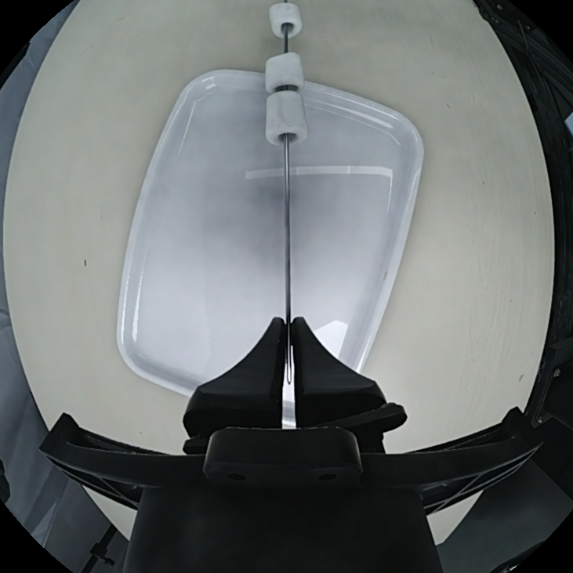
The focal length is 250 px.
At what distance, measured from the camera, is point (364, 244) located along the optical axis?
16.5 centimetres

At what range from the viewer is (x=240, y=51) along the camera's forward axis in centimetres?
14.6

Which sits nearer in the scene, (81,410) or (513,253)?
(513,253)

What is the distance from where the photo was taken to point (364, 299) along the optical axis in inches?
6.65

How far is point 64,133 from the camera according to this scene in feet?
0.509

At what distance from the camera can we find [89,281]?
0.176m

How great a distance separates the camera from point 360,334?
16.9 centimetres

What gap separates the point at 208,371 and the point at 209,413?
0.144m

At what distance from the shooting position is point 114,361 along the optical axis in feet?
0.612

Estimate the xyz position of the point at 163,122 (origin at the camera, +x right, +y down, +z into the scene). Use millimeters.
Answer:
(-103, -136, 157)

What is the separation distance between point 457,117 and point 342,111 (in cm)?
11.7

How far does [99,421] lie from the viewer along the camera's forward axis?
19.9cm

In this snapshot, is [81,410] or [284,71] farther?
[81,410]

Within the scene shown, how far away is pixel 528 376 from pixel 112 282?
18.16 inches

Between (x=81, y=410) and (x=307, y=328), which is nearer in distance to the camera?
(x=307, y=328)

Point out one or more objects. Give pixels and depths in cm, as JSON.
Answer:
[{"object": "metal skewer", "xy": [288, 235], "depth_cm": 10.8}]

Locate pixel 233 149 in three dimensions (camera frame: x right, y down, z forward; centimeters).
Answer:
(-3.8, -9.8, 15.6)

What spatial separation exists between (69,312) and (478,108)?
0.458m
